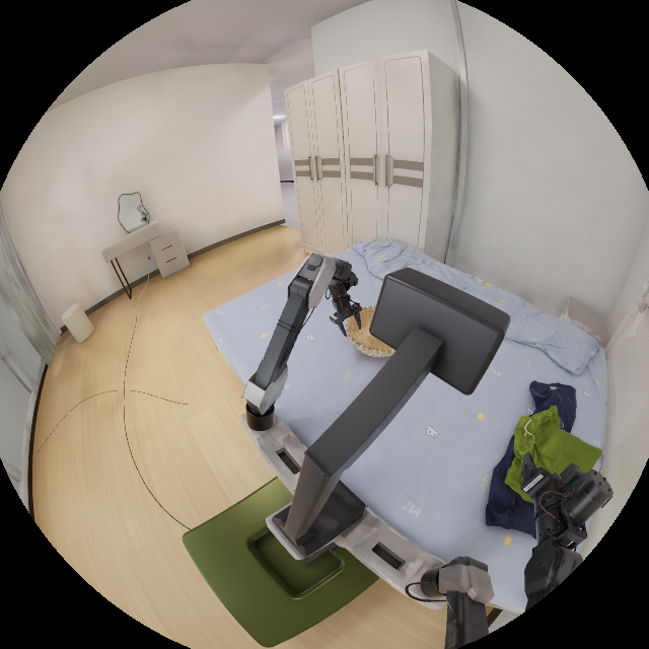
Seen from the camera, the dark navy garment at 511,513 lies at a depth of 373 mm.
Along the camera's viewing axis, the point at 561,432 is 476 mm out.
In camera coordinates, the point at 358,335 has a depth of 1014 mm.
